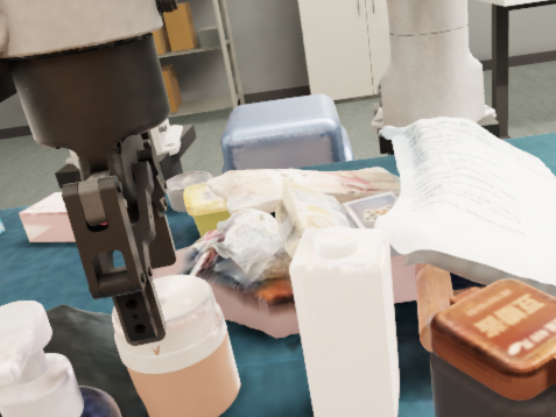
Input: Nearer to camera: the spot at pixel (467, 200), or the spot at pixel (72, 147)?
Output: the spot at pixel (72, 147)
Input: Could you estimate how far the dark canister at (532, 338) is from the camera?
Output: 22.8 cm
Input: What's the distance to the white plastic bag at (490, 213) from the camera position?
Output: 40.8 cm
